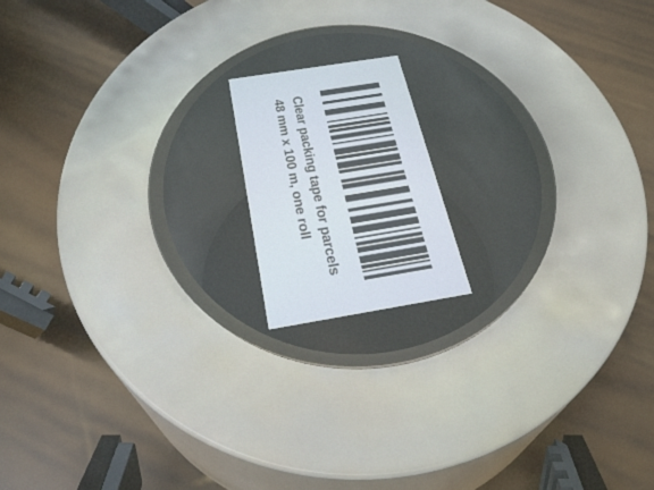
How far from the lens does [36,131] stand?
0.213 meters

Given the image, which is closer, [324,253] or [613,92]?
[324,253]

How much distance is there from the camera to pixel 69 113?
0.216 meters

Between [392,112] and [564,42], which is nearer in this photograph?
[392,112]

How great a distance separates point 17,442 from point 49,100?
102 mm

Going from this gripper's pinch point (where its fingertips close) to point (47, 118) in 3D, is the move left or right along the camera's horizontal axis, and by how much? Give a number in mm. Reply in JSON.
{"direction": "left", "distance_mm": 85}

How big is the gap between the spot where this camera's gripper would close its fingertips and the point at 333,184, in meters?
0.054

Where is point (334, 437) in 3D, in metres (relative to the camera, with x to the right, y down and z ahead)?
(0.001, 0.032, 0.121)

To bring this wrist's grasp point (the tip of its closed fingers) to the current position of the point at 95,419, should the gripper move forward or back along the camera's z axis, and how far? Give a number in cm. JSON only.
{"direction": "forward", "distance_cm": 3.0}

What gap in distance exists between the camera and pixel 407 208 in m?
0.142

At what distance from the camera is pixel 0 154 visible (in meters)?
0.209

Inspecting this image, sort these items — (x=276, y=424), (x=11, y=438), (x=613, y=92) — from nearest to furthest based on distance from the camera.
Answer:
(x=276, y=424)
(x=11, y=438)
(x=613, y=92)

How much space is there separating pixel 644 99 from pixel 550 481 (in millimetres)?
133

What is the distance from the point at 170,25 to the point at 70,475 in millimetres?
105

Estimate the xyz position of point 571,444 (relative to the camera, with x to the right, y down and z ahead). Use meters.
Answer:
(0.046, 0.038, 0.136)

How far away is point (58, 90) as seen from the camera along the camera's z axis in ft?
0.723

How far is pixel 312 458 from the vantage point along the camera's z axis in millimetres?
119

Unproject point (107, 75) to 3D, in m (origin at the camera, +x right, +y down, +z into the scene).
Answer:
(-0.067, -0.052, 0.223)

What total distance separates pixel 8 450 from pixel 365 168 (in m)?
0.105

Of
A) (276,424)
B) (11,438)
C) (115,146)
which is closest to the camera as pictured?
(276,424)

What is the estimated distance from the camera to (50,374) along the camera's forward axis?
177 mm

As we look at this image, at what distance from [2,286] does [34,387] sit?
0.035m

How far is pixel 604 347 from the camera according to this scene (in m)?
0.128

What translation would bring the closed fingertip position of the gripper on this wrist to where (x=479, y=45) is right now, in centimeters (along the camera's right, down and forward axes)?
(3.1, -8.7, 2.1)

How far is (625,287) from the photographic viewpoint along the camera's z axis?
0.438 ft

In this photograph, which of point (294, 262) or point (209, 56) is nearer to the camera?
point (294, 262)

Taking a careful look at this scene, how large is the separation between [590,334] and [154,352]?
0.077 meters
